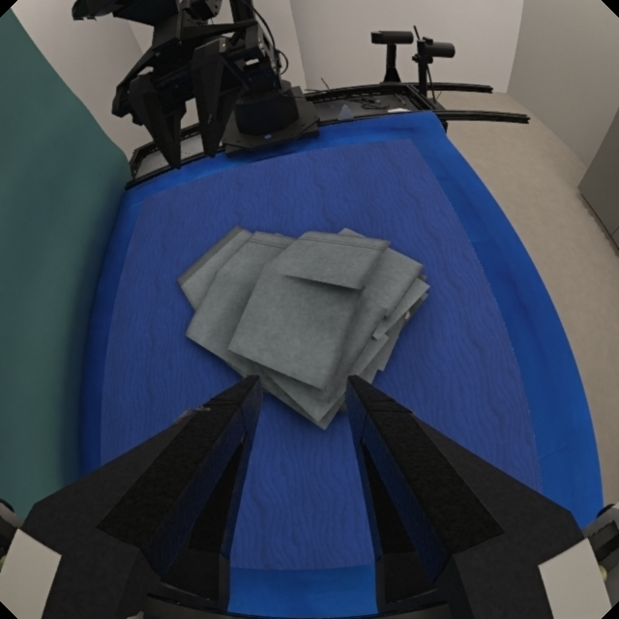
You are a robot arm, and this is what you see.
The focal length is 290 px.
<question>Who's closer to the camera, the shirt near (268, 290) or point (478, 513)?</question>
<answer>point (478, 513)</answer>
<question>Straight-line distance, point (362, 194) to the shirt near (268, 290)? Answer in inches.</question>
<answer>~7 inches</answer>
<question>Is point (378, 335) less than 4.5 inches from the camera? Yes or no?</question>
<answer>no</answer>
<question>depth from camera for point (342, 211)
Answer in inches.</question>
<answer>~13 inches</answer>
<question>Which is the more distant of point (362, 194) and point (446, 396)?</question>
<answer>point (362, 194)</answer>
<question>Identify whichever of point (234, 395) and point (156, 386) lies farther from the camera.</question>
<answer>point (156, 386)</answer>
